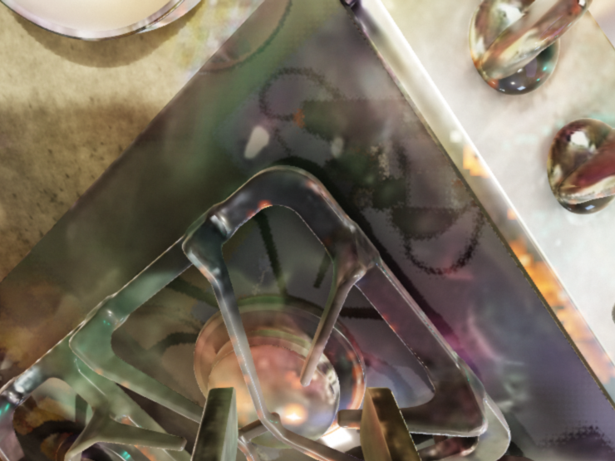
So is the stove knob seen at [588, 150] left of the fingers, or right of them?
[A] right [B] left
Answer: [A]
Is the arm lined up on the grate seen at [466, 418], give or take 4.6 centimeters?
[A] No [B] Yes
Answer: [A]
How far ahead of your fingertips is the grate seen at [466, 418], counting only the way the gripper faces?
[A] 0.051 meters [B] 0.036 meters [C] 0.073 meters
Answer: [A]
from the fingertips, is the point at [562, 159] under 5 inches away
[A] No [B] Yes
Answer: [A]
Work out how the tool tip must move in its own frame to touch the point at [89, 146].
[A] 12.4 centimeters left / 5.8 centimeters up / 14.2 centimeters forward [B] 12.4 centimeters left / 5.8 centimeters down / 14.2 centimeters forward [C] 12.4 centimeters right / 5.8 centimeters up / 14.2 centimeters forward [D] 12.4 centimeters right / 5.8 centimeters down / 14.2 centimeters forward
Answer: [A]
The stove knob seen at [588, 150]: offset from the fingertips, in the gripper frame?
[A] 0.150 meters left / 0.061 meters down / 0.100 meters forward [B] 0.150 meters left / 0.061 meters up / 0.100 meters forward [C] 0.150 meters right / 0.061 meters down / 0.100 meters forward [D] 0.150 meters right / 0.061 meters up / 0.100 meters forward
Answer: [D]
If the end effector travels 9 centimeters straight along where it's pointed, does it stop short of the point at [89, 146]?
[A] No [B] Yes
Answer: [B]
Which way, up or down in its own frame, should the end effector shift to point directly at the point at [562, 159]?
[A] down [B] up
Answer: [B]
